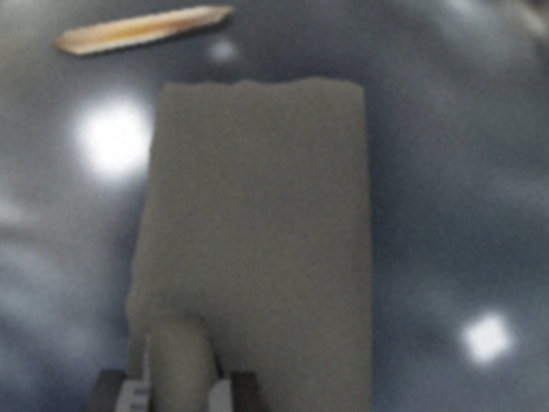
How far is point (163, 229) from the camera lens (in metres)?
0.088

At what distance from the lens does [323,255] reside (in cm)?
8.8

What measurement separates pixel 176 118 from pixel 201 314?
3.3 centimetres

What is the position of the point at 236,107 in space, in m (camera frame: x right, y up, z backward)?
(-0.006, 0.016, -0.093)

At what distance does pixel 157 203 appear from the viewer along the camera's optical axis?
0.291 feet

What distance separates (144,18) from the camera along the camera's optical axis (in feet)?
0.341

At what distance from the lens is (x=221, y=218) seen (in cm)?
8.9

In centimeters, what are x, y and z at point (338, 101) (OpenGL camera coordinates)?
(1.1, 1.7, -9.3)

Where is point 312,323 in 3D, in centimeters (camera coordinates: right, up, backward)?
(0.6, -1.8, -8.7)

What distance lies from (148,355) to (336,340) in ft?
0.095

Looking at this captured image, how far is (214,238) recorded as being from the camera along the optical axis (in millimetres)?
88

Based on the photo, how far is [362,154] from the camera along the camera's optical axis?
93 millimetres

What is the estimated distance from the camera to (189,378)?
73 mm

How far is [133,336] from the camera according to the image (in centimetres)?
8.3
